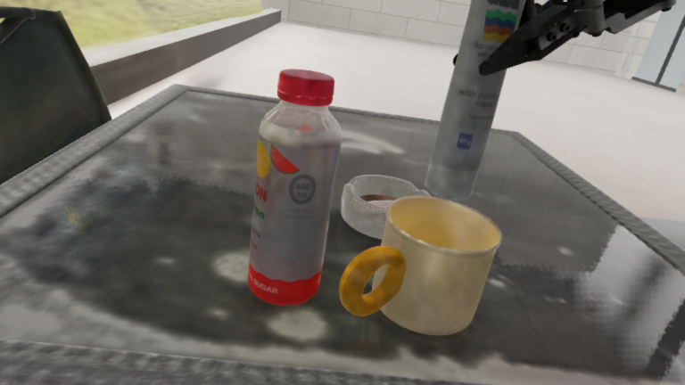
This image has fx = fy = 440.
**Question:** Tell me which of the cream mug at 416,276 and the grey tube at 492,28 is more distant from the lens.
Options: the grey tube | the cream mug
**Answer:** the cream mug

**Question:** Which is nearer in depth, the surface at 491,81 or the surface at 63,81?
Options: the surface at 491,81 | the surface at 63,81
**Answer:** the surface at 491,81

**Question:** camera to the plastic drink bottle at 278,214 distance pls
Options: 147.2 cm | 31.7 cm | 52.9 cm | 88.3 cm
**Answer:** 31.7 cm

